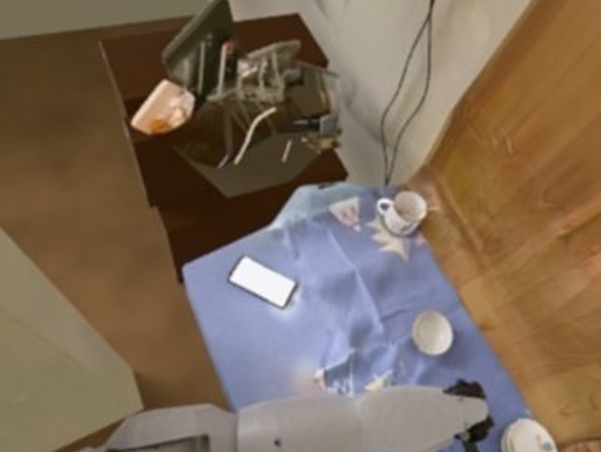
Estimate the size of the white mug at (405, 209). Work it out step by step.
Physical span: about 11.0 cm
Edge pixels: (385, 221), (424, 199)
Span in the image = sqrt((424 - 385)^2 + (221 - 199)^2) = 45 px
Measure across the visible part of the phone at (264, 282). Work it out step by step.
Physical span: about 14.1 cm
Edge pixels: (233, 267), (291, 296)
Span in the image = sqrt((291 - 233)^2 + (296 - 267)^2) = 65 px
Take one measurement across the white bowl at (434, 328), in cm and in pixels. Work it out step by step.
Physical span: about 9.1 cm
Edge pixels: (416, 317), (448, 348)
Span in the image = sqrt((448 - 416)^2 + (348 - 317)^2) = 45 px
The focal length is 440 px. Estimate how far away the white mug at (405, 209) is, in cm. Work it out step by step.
Distance = focal length * physical span / span in the image = 440 * 11.0 / 45 = 107.6 cm
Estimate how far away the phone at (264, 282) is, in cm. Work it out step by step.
Distance = focal length * physical span / span in the image = 440 * 14.1 / 65 = 95.4 cm
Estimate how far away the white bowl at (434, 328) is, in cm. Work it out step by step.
Distance = focal length * physical span / span in the image = 440 * 9.1 / 45 = 89.0 cm
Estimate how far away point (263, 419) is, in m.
0.569
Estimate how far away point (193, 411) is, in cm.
57.6
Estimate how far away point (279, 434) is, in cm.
55.6
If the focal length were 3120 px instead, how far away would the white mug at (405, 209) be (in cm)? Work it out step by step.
Distance = focal length * physical span / span in the image = 3120 * 11.0 / 45 = 762.7 cm
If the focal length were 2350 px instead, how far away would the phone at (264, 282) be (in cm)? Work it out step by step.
Distance = focal length * physical span / span in the image = 2350 * 14.1 / 65 = 509.8 cm
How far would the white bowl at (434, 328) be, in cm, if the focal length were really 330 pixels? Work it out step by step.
Distance = focal length * physical span / span in the image = 330 * 9.1 / 45 = 66.7 cm
